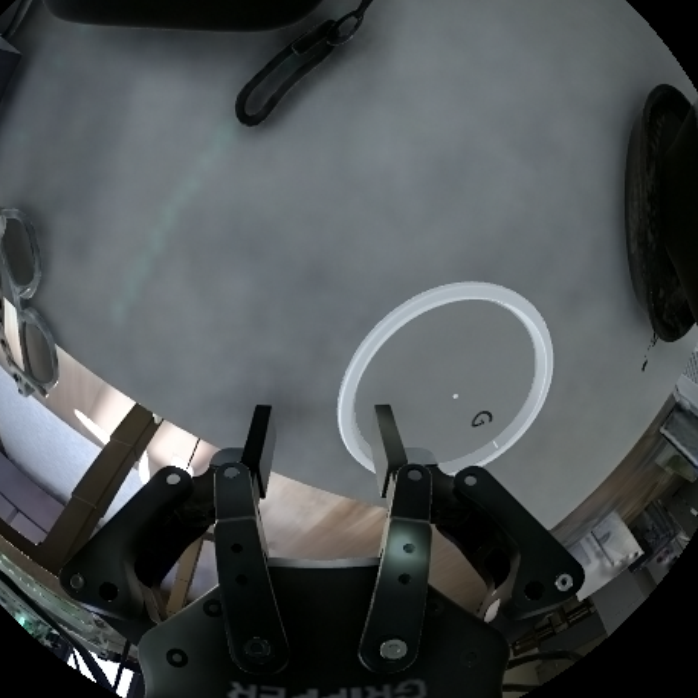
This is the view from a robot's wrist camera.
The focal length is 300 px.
> Are the gripper fingertips closer than 300 mm to point <498, 197>? Answer in JSON.
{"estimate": true}
> How far must the jaws travel forward to reach the level of point <347, 83>? (Unit: mm) Answer in JSON.
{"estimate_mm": 6}
> Give me the side offset to point <573, 417>, measured from the fingertips. (Unit: mm) Answer in JSON. Use signs: + is right.
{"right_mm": 172}
